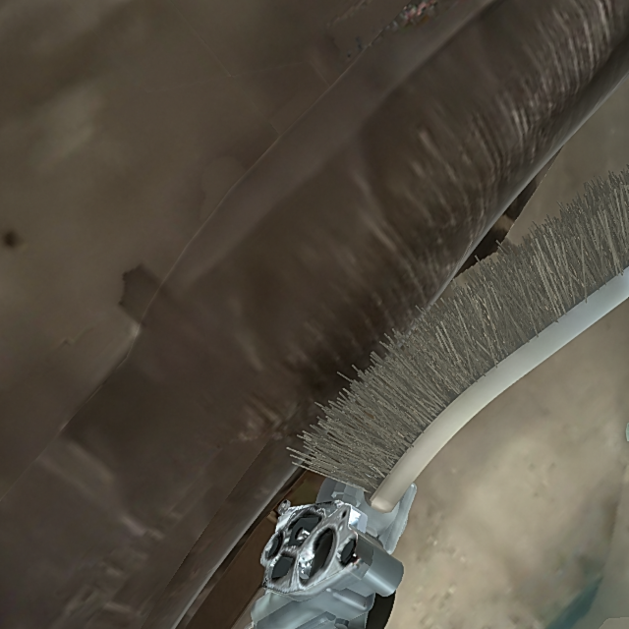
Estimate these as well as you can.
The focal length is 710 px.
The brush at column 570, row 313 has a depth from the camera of 23.1 cm.
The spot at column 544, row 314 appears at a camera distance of 23.2 cm.
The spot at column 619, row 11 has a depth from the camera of 25.5 cm.
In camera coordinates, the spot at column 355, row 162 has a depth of 22.6 cm.
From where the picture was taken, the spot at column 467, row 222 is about 26.1 cm away.
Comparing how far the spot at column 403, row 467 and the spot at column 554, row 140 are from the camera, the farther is the spot at column 554, row 140.
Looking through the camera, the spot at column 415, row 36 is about 22.7 cm away.
